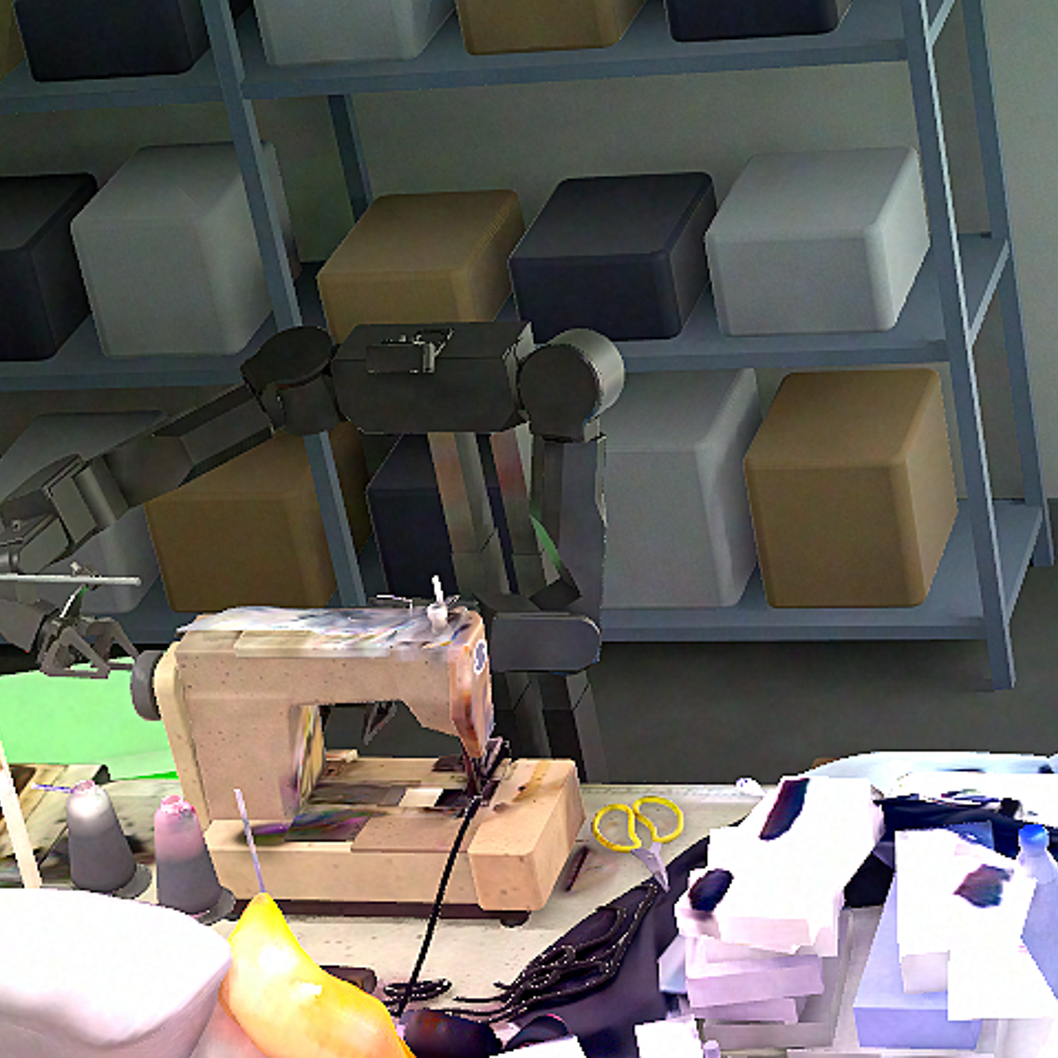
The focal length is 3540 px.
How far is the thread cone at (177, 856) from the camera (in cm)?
431.2
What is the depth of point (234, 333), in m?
6.337
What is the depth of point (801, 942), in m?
4.011
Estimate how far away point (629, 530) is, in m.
6.296
